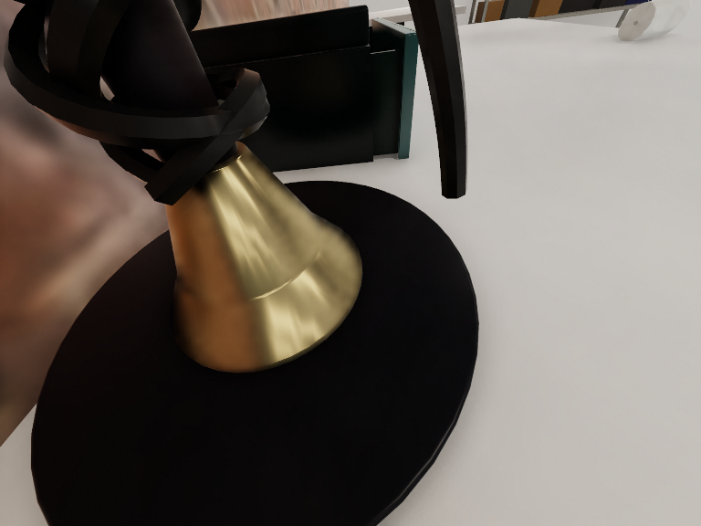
Between the point at (163,352) and the table lamp at pixel (320,410), the distance is 4.9 cm.
The point at (390,209) and the point at (311,274) are 5.4 cm apart.
Looking at the point at (311,274) and the point at (351,70), the one further back is the point at (351,70).
The photo places the point at (390,209) at a depth of 10.0 cm.
The table lamp at pixel (320,410) has a depth from the camera of 5.3 cm.
From where the picture was taken, the point at (392,43) is about 16.2 cm away.
The distance between the lens and the point at (369,278) is 7.6 cm.
